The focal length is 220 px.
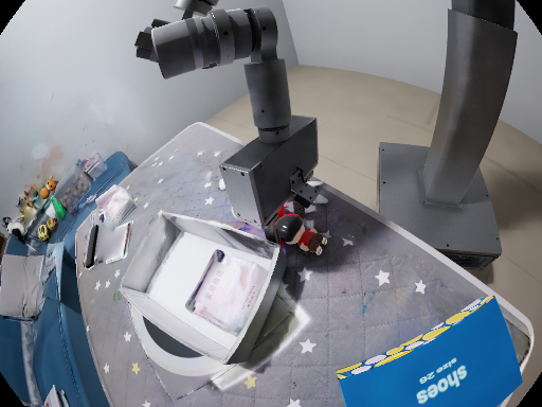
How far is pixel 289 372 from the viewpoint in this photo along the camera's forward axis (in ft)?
0.840

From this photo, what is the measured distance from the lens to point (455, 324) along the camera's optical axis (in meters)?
0.158

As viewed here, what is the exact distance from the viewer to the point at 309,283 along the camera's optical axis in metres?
0.337

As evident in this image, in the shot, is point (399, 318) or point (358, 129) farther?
point (358, 129)

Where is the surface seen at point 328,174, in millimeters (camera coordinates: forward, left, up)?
(1442, -390, 197)

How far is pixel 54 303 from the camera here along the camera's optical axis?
832mm

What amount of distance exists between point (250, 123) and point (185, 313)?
6.740 ft

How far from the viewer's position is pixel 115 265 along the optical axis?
473 millimetres

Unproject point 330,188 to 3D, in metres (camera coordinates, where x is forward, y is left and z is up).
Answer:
(0.443, -0.124, 0.032)

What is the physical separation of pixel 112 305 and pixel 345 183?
134.5cm

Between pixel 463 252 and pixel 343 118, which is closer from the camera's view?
pixel 463 252

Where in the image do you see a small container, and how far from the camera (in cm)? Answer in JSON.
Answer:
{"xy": [93, 167], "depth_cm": 150.2}

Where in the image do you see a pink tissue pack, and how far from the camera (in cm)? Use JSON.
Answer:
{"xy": [119, 207], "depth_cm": 55.9}

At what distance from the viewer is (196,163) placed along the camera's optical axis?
633 millimetres

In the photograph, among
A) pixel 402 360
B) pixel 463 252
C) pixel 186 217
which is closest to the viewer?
pixel 402 360

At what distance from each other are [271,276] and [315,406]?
21.3 centimetres

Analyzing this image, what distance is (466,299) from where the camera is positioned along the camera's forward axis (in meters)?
0.230

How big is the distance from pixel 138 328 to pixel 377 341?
1.477 ft

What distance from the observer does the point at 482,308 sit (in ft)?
0.500

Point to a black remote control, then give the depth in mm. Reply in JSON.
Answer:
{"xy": [91, 255], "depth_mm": 505}
